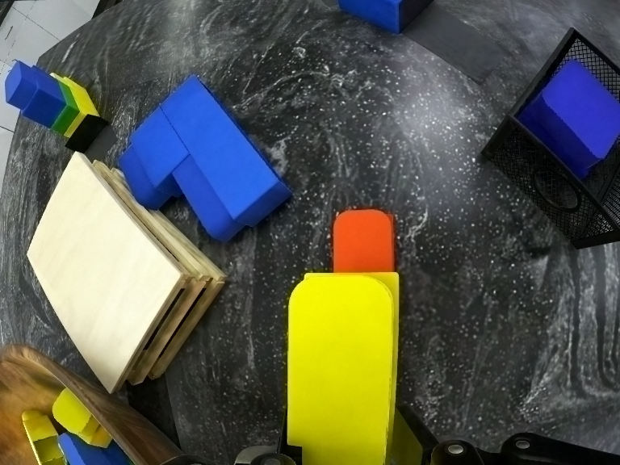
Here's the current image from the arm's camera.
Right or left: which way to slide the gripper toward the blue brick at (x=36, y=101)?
From what I can see, left.

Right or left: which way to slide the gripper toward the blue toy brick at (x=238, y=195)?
From what I can see, left.

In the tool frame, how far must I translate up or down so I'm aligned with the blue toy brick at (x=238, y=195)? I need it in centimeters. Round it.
You'd move 11 centimeters up.

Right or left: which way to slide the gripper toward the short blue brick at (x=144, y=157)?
From what I can see, left.

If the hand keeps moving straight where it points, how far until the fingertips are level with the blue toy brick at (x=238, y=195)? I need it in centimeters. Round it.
Roughly 8 centimeters.

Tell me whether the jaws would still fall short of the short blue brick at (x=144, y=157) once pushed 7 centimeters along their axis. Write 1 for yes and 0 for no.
1

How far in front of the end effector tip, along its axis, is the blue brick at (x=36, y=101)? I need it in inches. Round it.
Around 3 inches to go.

